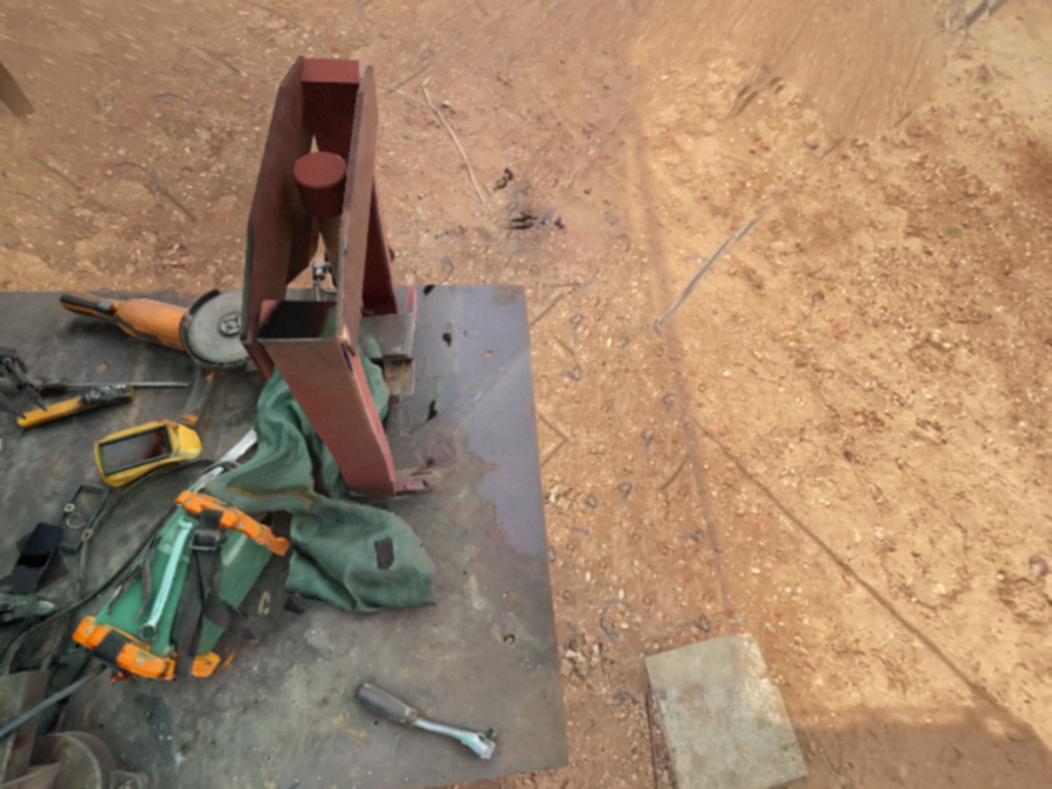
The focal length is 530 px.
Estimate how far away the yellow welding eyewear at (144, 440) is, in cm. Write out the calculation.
True size ~ 8.4 cm
Endpoints: (139, 426), (153, 467)
Size in pixels = sqrt((153 - 139)**2 + (467 - 426)**2) = 43 px
Depth = focal length * true size / size in pixels = 530 * 8.4 / 43 = 103.5 cm
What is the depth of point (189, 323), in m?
1.082
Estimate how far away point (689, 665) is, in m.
1.689
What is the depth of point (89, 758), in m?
0.807
